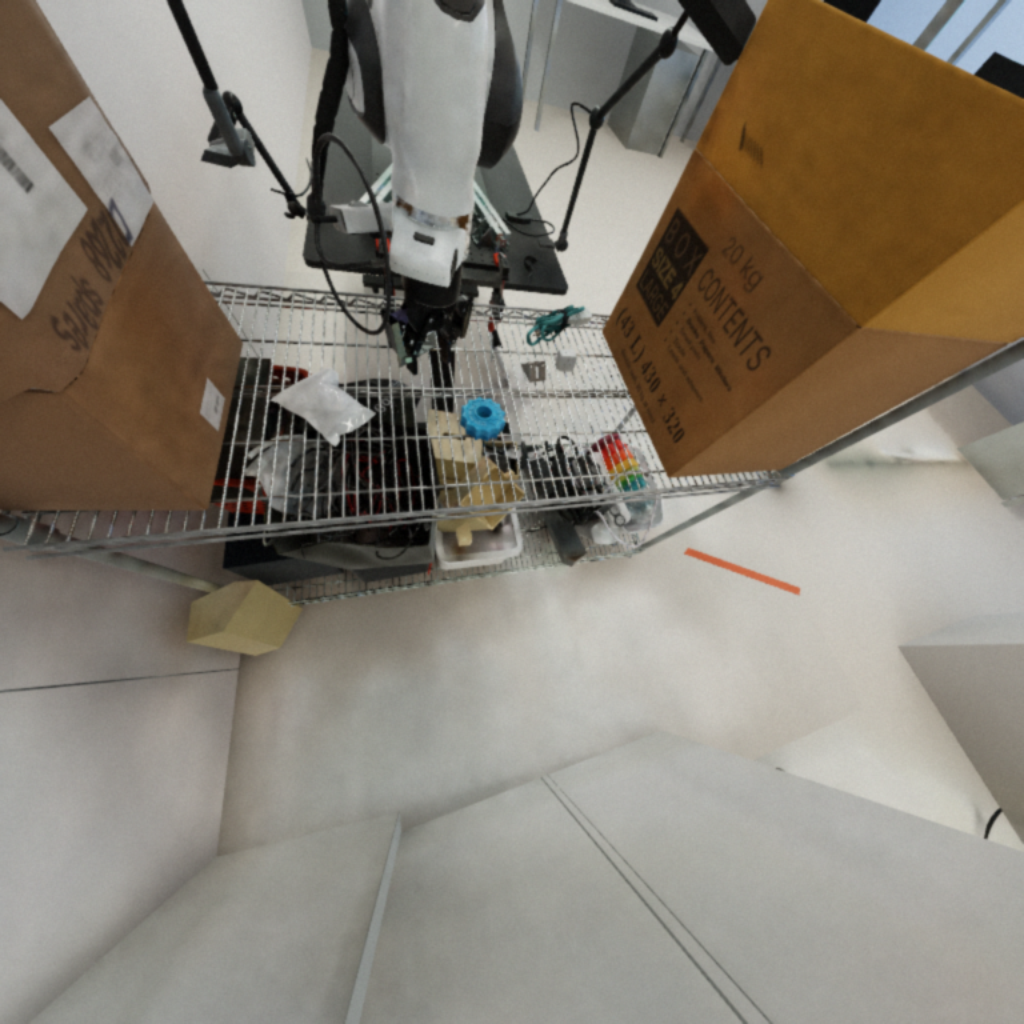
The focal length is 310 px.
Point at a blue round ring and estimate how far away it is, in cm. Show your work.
Location: (488, 415)
Endpoints: (461, 417), (505, 421)
Span in pixels = √((505 − 461)² + (421 − 417)²) = 44 px
True span ≈ 8.0 cm
Distance from the camera = focal length × true span / span in pixels = 310 × 8.0 / 44 = 56.4 cm
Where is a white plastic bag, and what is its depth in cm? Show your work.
Location: (334, 418)
Endpoints: (299, 381), (347, 433)
Span in pixels = √((347 − 299)² + (433 − 381)²) = 71 px
True span ≈ 11.7 cm
Distance from the camera = focal length × true span / span in pixels = 310 × 11.7 / 71 = 51.1 cm
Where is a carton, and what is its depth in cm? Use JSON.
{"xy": [911, 131], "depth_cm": 30.1}
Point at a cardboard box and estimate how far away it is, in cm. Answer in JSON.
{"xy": [710, 332], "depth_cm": 52.2}
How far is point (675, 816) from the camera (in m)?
0.650
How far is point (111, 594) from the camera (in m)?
0.590
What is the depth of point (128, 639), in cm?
61.4
